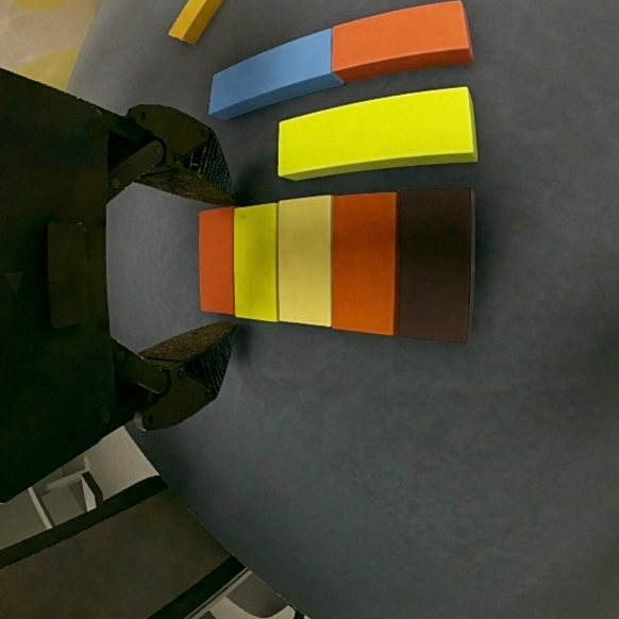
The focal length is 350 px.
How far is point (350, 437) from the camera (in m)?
0.171
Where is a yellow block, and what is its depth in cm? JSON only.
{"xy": [254, 219], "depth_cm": 16.5}
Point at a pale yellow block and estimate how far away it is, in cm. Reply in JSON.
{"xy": [303, 267], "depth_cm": 15.5}
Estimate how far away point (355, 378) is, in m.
0.165
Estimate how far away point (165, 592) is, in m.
0.215
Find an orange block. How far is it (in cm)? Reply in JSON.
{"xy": [358, 261], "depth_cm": 14.1}
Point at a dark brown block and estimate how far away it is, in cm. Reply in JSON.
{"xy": [430, 263], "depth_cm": 12.7}
